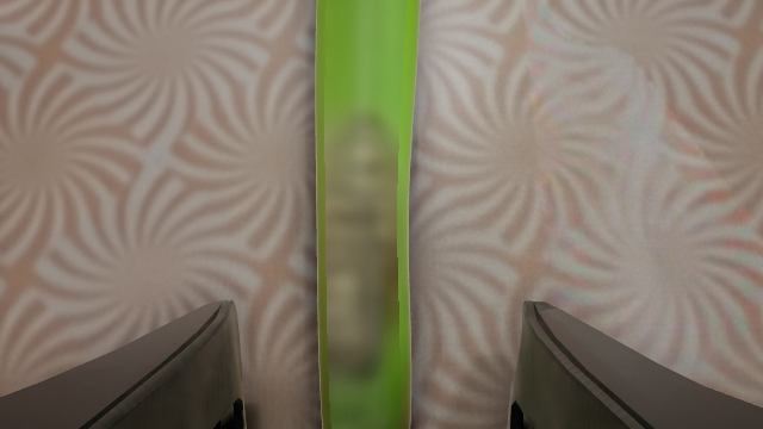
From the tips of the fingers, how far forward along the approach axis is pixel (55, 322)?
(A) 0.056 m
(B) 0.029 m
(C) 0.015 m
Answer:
C
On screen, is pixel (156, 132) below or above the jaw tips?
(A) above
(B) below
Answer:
A
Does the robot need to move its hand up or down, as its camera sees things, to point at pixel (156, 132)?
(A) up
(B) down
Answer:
A
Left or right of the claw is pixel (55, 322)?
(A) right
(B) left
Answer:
B
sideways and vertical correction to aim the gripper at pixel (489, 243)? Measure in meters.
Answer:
0.016 m to the right; 0.003 m up
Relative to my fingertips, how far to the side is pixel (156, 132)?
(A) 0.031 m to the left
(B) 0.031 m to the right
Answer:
A
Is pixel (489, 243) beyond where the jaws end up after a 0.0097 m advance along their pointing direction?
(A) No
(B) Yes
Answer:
B
